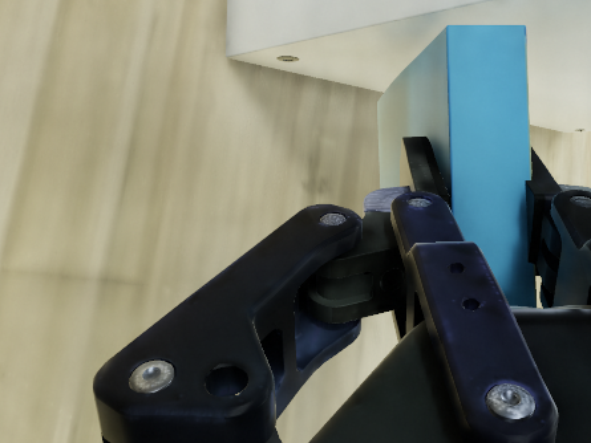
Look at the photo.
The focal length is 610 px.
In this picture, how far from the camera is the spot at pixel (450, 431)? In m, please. Depth: 0.078 meters.
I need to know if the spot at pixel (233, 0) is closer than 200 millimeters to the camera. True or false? False
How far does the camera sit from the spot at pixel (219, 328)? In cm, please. The spot at pixel (219, 328) sits about 9.5 centimeters away.
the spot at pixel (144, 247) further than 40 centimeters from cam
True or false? False
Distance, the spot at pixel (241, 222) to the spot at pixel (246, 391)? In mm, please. The distance is about 194 millimeters.
